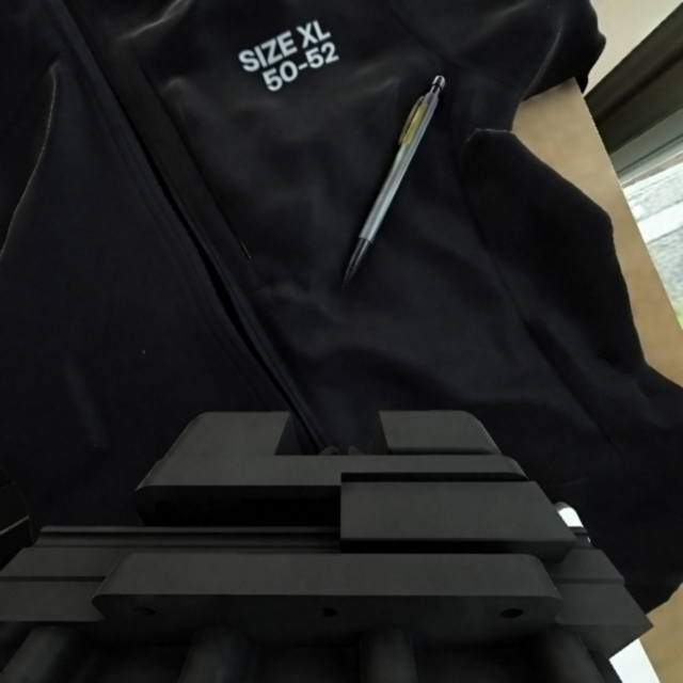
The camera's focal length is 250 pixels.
**What's the straight distance from the mechanical pencil seen at (386,191) over to the spot at (616,344)?
A) 3.9 centimetres
B) 8.2 centimetres
C) 17.2 centimetres**
C) 17.2 centimetres

**How far is the spot at (560,331) from where the picture was taken?
A) 16.0 centimetres
B) 31.5 centimetres**
A) 16.0 centimetres

**How far from the spot at (662,499) is the spot at (577,415)?
A) 4.1 centimetres
B) 2.0 centimetres
C) 8.7 centimetres
D) 0.9 centimetres**
C) 8.7 centimetres

**Does the mechanical pencil seen at (386,191) fall at a range of less than 8.3 centimetres from the camera?
A) No
B) Yes**
A) No

**How far is the spot at (662,499) from where the picture was taken?
A) 17.0 centimetres
B) 25.7 centimetres**
A) 17.0 centimetres

**How far does the spot at (355,427) lie from the point of view of this shot?
A) 8.7 centimetres
B) 17.0 centimetres**
B) 17.0 centimetres

**what is distance between the spot at (306,247) and the spot at (355,427)
A) 12.2 centimetres
B) 25.3 centimetres**
A) 12.2 centimetres

